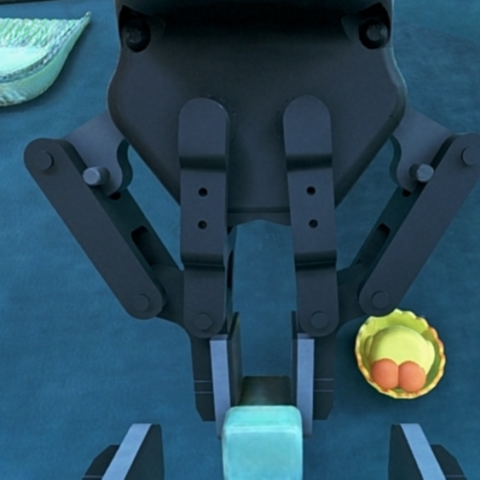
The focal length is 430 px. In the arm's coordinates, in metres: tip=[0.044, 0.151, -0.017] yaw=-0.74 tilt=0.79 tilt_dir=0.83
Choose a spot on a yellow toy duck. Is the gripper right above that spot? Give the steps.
Yellow toy duck: at (401, 352)
Where the gripper would land: (276, 455)
Gap right in the image ~ 0.060 m
Gap up in the image ~ 0.052 m
Image right, in the arm's axes = (cos(yaw), sin(yaw)) = (cos(-0.74), sin(-0.74)) = (0.738, -0.674)
Image up, in the arm's axes = (-sin(yaw), cos(yaw)) = (0.674, 0.738)
Move = gap right * image right + gap up * image up = 0.060 * (0.738, -0.674) + 0.052 * (0.674, 0.738) = (0.079, -0.002) m
New position = tip + move = (0.044, 0.151) + (0.079, -0.002) = (0.123, 0.149) m
Length of the move = sqrt(0.079**2 + (-0.002)**2) = 0.079 m
Lined up (within 0.02 m)? 0.079 >= 0.02, so no
